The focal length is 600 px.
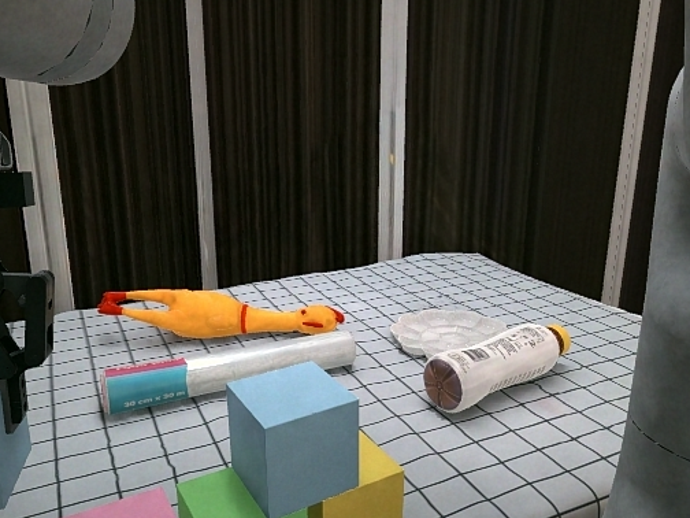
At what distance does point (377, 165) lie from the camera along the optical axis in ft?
4.336

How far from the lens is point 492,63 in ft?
4.180

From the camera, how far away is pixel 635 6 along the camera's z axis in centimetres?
125.1

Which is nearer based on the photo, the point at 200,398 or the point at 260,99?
the point at 200,398

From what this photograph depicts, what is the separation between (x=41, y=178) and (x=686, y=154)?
0.990 m

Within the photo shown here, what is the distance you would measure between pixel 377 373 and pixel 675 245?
1.462ft

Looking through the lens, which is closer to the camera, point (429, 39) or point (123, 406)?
point (123, 406)

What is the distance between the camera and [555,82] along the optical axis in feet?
4.226

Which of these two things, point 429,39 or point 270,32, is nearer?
point 429,39

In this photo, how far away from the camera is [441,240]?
53.38 inches

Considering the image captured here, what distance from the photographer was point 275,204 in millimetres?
1453

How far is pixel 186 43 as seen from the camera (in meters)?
1.337

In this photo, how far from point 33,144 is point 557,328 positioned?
86.2cm

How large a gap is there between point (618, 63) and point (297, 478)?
1.209m

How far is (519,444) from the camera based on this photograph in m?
0.609

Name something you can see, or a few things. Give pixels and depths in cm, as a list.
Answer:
- plastic food wrap roll [163, 374]: 66.4 cm
- rubber chicken [200, 304]: 83.6 cm
- light blue cube [284, 426]: 38.5 cm
- white drink bottle [449, 372]: 64.4 cm

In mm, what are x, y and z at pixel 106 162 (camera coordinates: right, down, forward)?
(-449, -181, 1137)

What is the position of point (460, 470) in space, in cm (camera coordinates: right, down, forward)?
(10.8, 19.7, 56.2)
